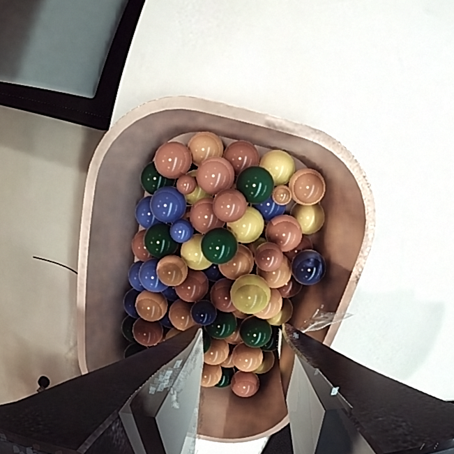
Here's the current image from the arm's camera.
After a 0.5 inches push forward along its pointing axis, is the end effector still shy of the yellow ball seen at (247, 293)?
Yes.

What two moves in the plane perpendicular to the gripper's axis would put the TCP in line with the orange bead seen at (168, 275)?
Left 1.3 inches; up 0.4 inches.

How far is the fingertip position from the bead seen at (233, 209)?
1.9 inches.

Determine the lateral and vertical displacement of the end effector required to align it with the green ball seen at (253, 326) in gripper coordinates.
Right 0.2 inches; down 0.8 inches.

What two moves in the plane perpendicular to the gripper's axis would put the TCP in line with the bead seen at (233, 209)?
Left 0.1 inches; up 1.6 inches.

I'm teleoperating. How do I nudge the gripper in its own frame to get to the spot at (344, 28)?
Right 2.2 inches; up 5.2 inches; forward 2.7 inches.

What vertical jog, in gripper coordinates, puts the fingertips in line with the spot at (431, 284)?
Down 0.6 inches.

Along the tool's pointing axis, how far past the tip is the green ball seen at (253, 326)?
1.5 inches.

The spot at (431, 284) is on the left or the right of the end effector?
Right.

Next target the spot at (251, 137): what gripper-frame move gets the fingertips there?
Right 0.1 inches; up 2.8 inches; forward 1.8 inches.

